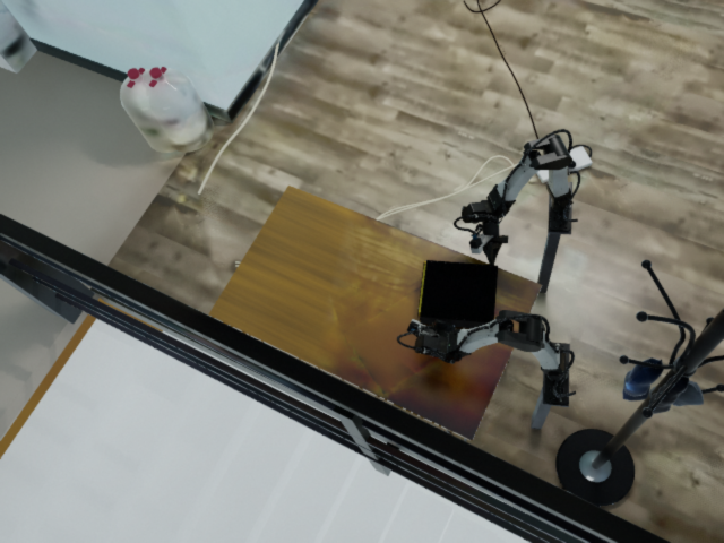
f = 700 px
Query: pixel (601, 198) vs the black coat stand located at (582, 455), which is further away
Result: pixel (601, 198)
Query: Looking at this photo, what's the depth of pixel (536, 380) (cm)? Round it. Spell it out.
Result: three hundred one centimetres
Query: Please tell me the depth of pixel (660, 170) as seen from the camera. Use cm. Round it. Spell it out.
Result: three hundred thirty-five centimetres
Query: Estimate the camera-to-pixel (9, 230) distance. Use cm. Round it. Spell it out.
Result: two hundred forty-six centimetres
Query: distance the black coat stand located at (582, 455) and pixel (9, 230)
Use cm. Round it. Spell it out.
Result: two hundred thirty-three centimetres
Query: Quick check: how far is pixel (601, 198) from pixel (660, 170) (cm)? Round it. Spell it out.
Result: thirty-two centimetres
